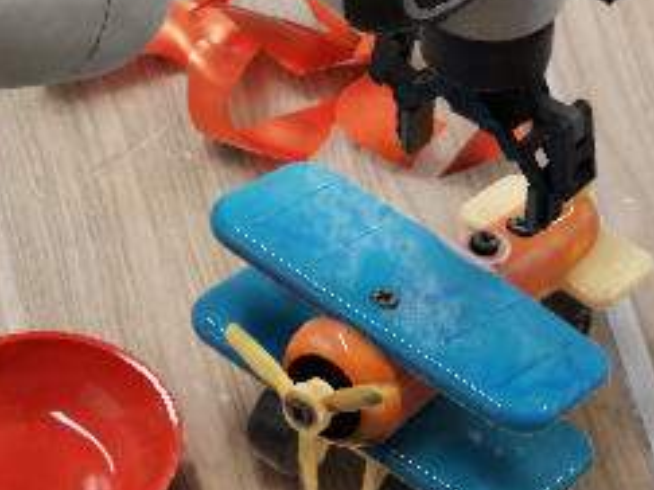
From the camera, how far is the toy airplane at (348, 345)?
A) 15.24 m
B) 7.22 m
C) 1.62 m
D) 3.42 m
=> D
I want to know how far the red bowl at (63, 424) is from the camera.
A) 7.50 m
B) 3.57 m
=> B
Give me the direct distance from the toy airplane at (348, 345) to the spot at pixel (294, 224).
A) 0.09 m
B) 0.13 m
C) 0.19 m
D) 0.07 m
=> A
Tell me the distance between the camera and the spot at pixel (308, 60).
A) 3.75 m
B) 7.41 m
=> A
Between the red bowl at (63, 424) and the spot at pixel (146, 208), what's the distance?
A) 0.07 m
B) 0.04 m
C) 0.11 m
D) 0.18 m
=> D
